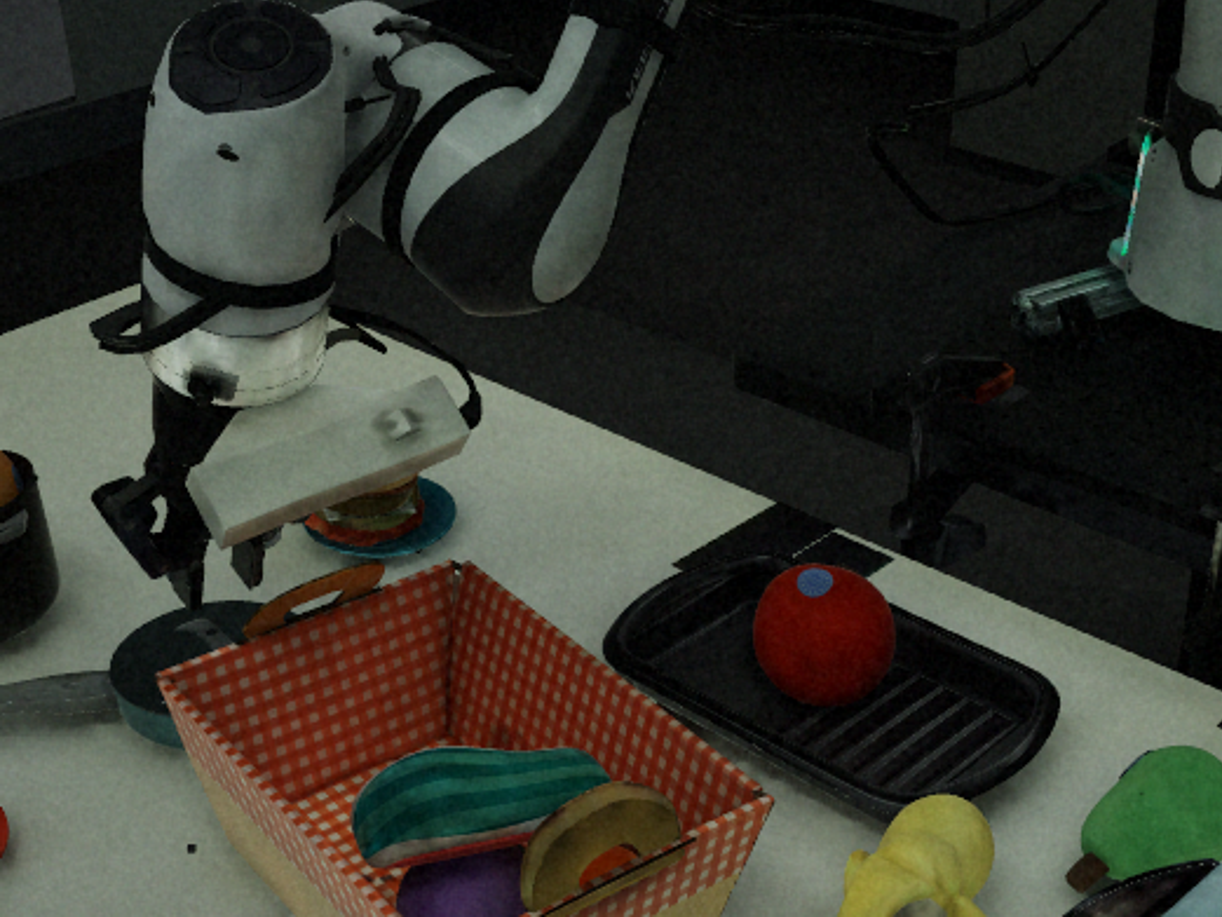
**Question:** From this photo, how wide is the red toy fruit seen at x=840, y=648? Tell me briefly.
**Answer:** I'd put it at 7.9 cm.

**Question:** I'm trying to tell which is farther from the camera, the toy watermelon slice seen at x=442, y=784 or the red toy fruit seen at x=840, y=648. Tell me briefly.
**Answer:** I'd go with the red toy fruit.

